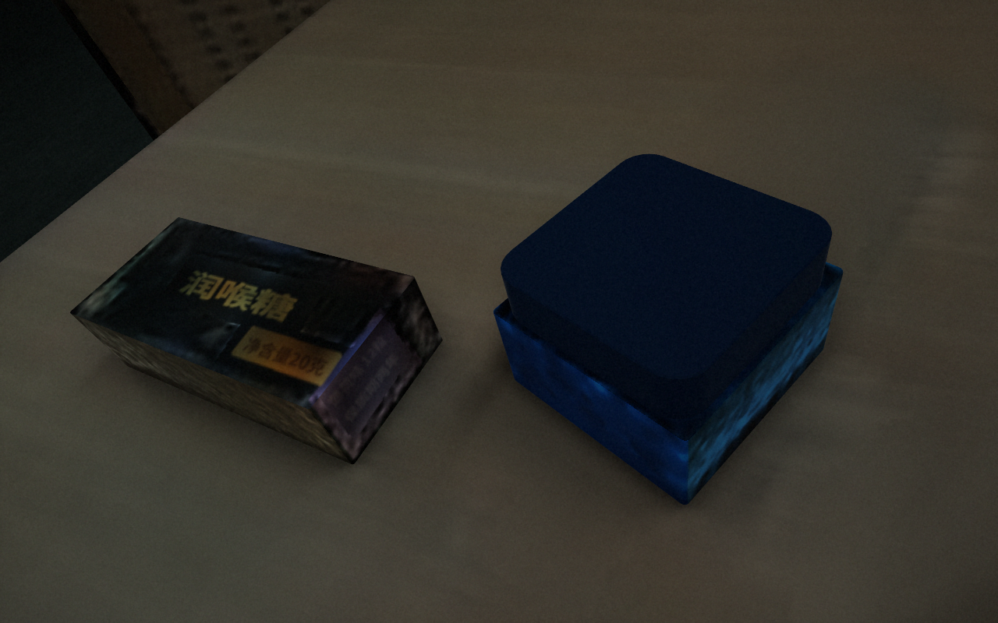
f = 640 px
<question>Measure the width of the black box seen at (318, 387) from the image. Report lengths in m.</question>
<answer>0.057 meters</answer>
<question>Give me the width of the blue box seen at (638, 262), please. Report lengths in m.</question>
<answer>0.075 meters</answer>
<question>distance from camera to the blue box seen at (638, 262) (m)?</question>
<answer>0.152 meters</answer>
